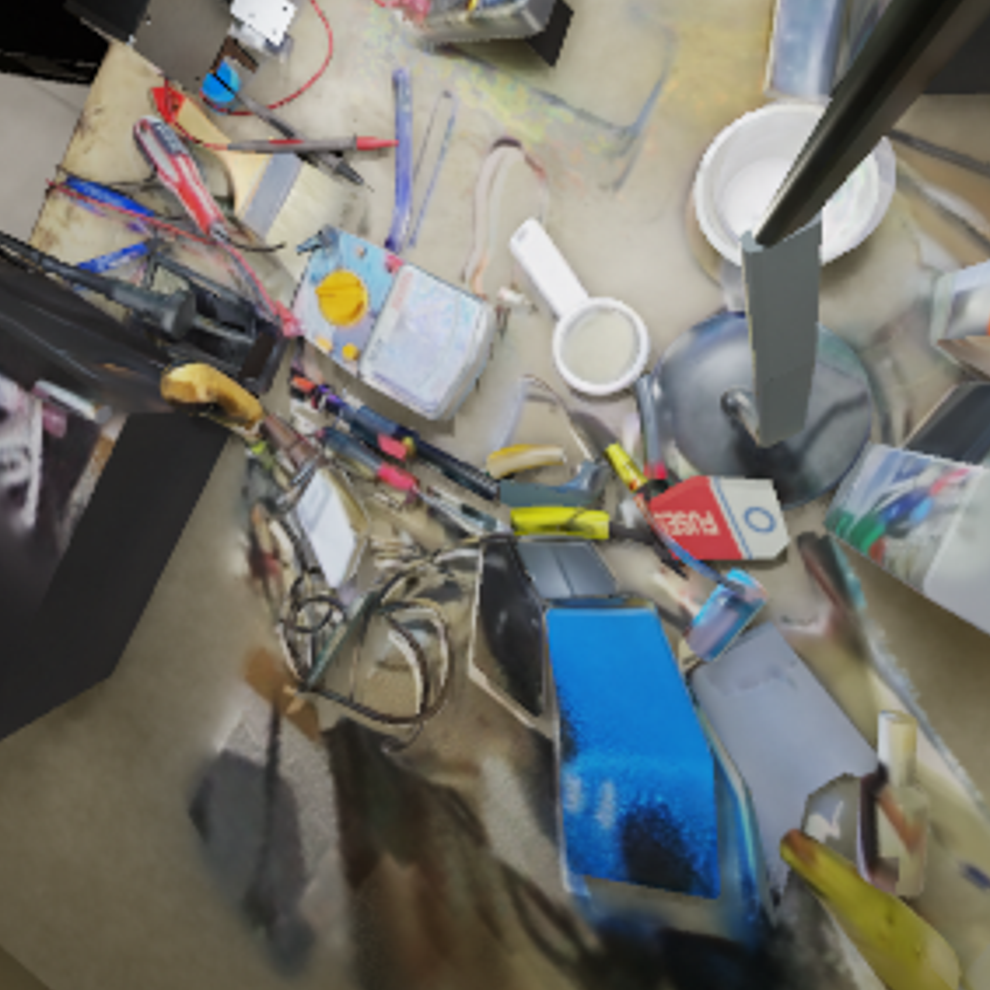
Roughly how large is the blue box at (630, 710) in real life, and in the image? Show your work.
Real size ≈ 22.2 cm
Edge pixels: (621, 598), (645, 884)
Apparent size = √((645 − 621)² + (884 − 598)²) = 287 px
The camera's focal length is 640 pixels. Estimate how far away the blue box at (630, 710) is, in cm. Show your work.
Distance = focal length × real size / apparent size = 640 × 22.2 / 287 = 49.5 cm
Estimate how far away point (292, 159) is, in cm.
52.6
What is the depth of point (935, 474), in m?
0.350
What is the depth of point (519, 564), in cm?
50.7
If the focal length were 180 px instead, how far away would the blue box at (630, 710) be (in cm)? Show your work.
Distance = focal length × real size / apparent size = 180 × 22.2 / 287 = 13.9 cm
